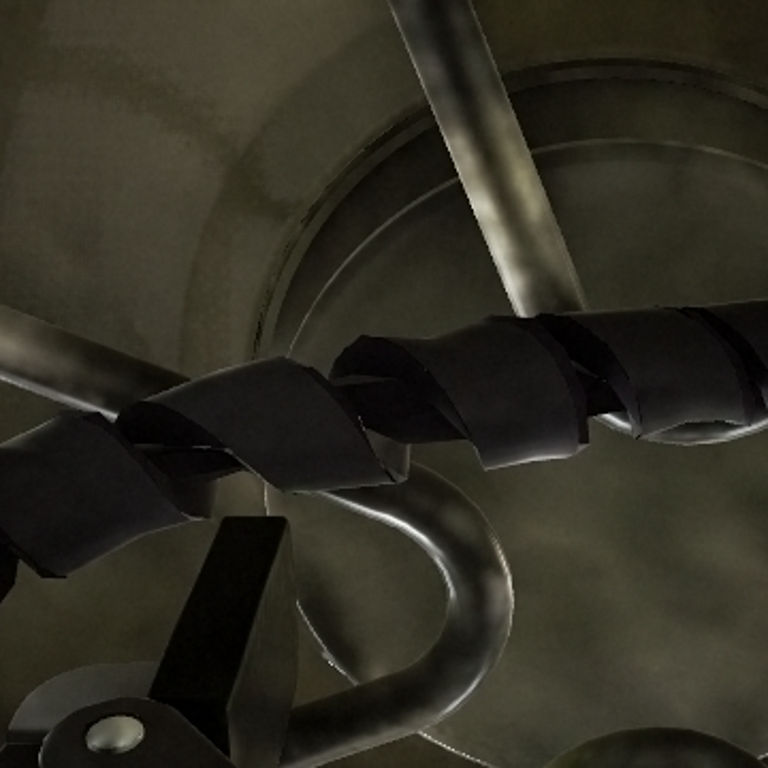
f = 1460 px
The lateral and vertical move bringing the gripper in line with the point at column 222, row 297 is 5.8 cm to the left and 2.0 cm up.
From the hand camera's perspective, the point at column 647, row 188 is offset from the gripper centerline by 4.1 cm up.
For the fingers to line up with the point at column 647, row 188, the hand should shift 0.4 cm to the left.
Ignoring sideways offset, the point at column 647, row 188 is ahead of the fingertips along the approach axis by 0.6 cm.
